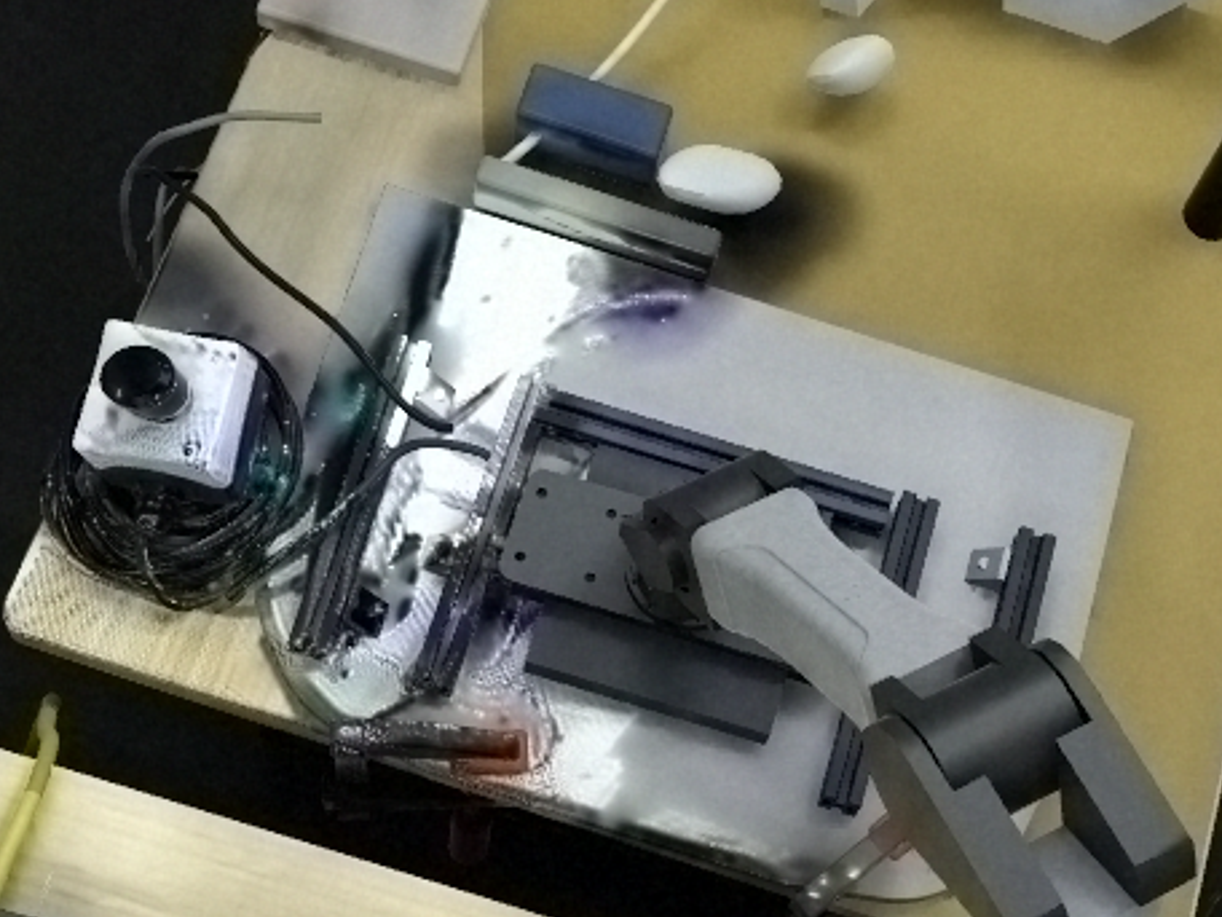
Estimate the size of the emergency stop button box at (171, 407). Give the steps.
True size: about 10.6 cm
Edges: (148, 530), (186, 335)
Size in pixels = sqrt((186 - 148)^2 + (530 - 335)^2) = 199 px
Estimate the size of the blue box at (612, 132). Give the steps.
True size: about 9.1 cm
Edges: (517, 102), (664, 149)
Size in pixels = sqrt((664 - 517)^2 + (149 - 102)^2) = 154 px
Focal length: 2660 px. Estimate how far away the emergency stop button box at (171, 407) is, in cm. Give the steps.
Distance = focal length * true size / size in pixels = 2660 * 10.6 / 199 = 141.7 cm
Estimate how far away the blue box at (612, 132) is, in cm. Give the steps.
Distance = focal length * true size / size in pixels = 2660 * 9.1 / 154 = 157.2 cm
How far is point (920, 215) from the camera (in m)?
1.644
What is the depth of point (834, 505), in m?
1.512
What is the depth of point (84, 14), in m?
2.558
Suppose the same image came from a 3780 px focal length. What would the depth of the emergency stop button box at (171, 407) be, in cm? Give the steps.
Distance = focal length * true size / size in pixels = 3780 * 10.6 / 199 = 201.3 cm
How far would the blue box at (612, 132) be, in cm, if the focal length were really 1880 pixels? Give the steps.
Distance = focal length * true size / size in pixels = 1880 * 9.1 / 154 = 111.1 cm
